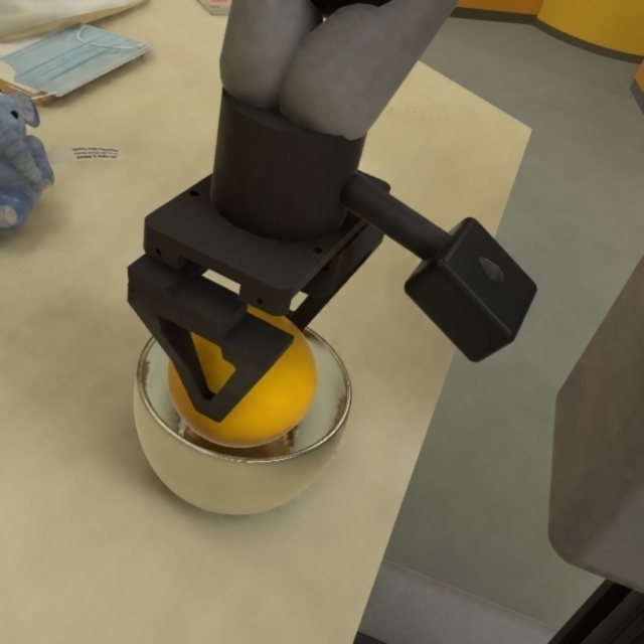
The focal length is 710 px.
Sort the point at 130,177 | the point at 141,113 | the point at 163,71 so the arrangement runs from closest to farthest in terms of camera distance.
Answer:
the point at 130,177, the point at 141,113, the point at 163,71

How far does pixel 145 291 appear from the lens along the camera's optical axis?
0.901 feet

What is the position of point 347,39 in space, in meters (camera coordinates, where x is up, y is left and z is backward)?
(0.095, -0.009, -0.239)

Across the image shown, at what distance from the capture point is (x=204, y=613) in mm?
334

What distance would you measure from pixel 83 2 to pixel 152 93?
201 mm

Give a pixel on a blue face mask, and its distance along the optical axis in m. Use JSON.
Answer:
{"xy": [77, 49], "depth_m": 0.744}

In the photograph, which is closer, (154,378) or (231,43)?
(231,43)

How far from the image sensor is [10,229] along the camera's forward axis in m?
0.49

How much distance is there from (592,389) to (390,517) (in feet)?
0.58

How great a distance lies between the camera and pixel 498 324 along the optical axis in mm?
255

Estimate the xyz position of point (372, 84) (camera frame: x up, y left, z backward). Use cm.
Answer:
(8.1, -1.7, -24.3)

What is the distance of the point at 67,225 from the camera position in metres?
0.53

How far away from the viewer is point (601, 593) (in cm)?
63.2

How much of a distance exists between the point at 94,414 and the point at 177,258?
177mm

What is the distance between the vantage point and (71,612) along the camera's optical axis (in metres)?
0.32

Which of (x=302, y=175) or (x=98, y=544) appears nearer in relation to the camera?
(x=302, y=175)

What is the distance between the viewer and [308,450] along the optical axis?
33.5cm

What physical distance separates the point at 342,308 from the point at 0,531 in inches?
10.84
